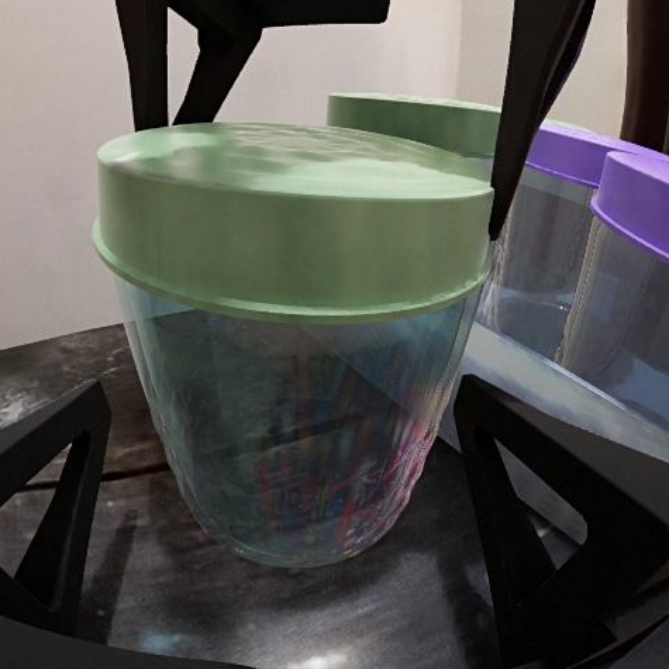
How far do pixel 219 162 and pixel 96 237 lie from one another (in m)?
0.03

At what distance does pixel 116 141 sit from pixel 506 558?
0.444ft

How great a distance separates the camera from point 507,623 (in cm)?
8.1

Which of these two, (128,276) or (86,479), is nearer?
(128,276)

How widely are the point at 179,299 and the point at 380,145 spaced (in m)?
0.07

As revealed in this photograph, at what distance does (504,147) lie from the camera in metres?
0.07

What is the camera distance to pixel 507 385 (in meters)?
0.14

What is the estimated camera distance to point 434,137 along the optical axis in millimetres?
142

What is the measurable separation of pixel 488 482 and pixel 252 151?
0.312 ft

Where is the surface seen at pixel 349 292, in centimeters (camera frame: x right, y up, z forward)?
(0.2, 0.6, 6.2)

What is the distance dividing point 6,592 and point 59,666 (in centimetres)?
4.5

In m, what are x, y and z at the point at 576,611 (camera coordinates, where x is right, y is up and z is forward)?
(0.046, -0.053, 0.059)

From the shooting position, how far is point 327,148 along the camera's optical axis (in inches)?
3.41

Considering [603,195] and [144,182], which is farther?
[603,195]

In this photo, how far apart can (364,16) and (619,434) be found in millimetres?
157

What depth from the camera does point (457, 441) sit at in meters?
0.17

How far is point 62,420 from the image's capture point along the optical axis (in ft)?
0.27

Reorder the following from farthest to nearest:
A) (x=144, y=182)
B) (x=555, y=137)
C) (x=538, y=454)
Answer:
(x=555, y=137) > (x=538, y=454) > (x=144, y=182)

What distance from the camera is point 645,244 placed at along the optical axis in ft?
0.29

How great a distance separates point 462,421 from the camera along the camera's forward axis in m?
0.11

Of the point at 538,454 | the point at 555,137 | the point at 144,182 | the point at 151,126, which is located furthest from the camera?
the point at 555,137

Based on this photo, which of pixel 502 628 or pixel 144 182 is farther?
pixel 502 628

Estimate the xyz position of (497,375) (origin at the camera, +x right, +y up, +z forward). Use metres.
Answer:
(0.057, -0.015, 0.139)
